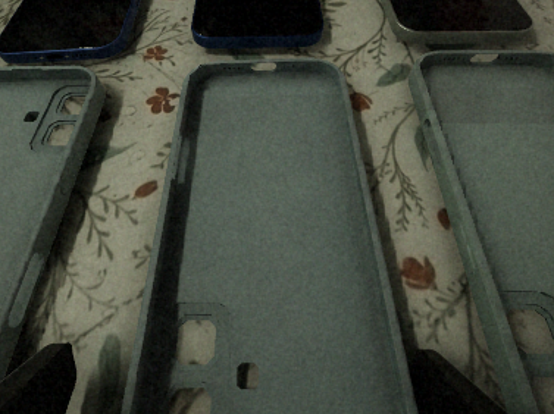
estimated depth of the point at (184,147) - 135 millimetres
closer one (the point at (182,251), the point at (463,113)) - the point at (182,251)
the point at (99,204) depth - 127 millimetres
